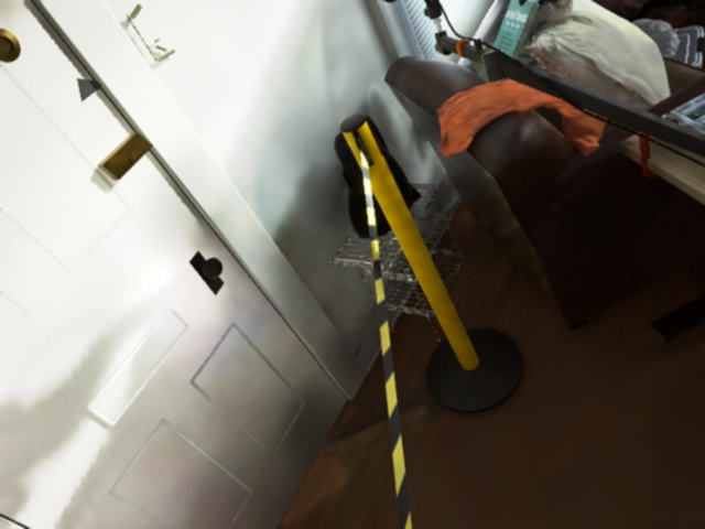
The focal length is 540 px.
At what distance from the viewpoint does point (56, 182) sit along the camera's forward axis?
1.160 meters

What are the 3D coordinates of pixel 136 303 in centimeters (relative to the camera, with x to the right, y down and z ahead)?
(-53.0, 9.6, 132.7)

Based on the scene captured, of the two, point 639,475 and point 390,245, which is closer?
point 639,475

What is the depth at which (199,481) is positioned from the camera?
1522 mm

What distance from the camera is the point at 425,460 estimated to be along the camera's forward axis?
5.714 feet

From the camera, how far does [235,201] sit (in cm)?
152.0

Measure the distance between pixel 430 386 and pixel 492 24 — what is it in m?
1.730

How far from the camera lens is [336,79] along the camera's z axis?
72.92 inches

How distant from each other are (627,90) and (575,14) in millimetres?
271

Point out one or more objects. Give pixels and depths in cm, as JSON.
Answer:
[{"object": "barrier stanchion post", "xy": [475, 374], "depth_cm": 183.7}]

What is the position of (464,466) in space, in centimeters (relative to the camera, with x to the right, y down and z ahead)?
(34.5, 62.4, 167.3)

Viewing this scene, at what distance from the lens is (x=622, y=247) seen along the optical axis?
1623 mm

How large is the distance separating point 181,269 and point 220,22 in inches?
26.56

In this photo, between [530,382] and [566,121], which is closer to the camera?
[566,121]

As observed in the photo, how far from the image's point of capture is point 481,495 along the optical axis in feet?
5.218

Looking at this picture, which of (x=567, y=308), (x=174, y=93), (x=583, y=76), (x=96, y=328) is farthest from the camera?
(x=567, y=308)

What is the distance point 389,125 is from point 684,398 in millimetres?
1352

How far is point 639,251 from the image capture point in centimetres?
166.0
